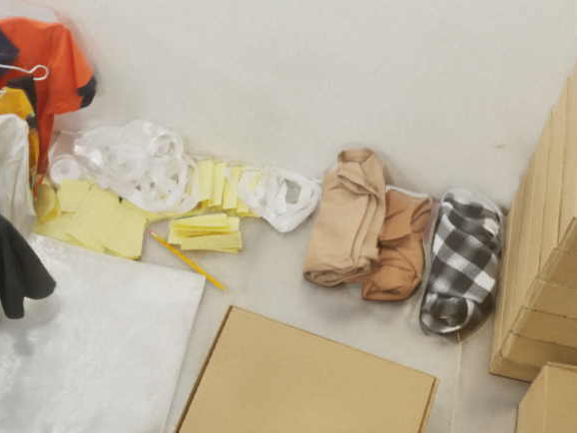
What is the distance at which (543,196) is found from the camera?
167.2 cm

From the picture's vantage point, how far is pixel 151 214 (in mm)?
1999

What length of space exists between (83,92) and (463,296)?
0.76 metres

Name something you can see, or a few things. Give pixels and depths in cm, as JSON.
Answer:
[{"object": "beige folded clothing", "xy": [344, 250], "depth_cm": 189.2}, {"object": "stacked box", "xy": [550, 264], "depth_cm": 155.0}]

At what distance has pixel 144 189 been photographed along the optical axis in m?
1.97

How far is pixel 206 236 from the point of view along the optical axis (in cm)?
195.7

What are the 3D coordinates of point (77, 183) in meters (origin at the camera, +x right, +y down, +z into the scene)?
(-0.394, -0.061, 2.004)

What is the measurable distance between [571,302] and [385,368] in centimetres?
33.1

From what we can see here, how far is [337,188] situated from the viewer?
77.48 inches

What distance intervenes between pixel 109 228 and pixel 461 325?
65.6cm

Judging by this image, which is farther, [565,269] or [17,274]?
[17,274]

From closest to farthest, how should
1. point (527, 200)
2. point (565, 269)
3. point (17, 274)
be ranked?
point (565, 269) < point (17, 274) < point (527, 200)

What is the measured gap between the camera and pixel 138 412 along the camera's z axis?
1.79 m

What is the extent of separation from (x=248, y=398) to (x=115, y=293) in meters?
0.34

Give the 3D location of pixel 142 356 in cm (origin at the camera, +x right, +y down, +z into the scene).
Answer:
(-25.1, 24.1, 184.7)

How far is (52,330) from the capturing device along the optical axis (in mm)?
1861

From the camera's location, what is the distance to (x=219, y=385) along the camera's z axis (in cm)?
174.0

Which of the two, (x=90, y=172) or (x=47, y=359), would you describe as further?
(x=90, y=172)
